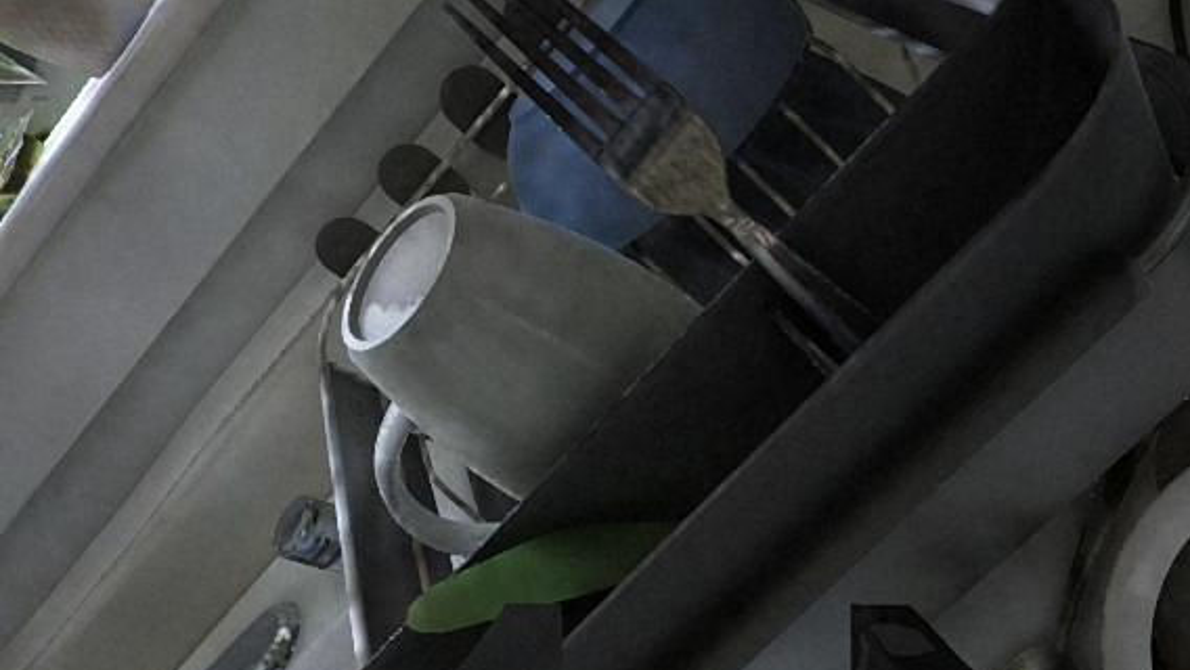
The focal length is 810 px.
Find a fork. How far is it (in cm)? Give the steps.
Position in the image: (675, 137)
Edge pixels: (627, 192), (701, 115)
Size in pixels = √((701 − 627)² + (192 − 115)²) = 107 px
Physical size ≈ 2.6 cm
Depth = focal length × physical size ÷ size in pixels = 810 × 2.6 ÷ 107 = 19.7 cm
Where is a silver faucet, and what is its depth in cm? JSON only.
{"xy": [267, 658], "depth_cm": 54.4}
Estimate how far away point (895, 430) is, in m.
0.190
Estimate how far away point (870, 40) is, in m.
0.461
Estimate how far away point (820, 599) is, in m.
0.206
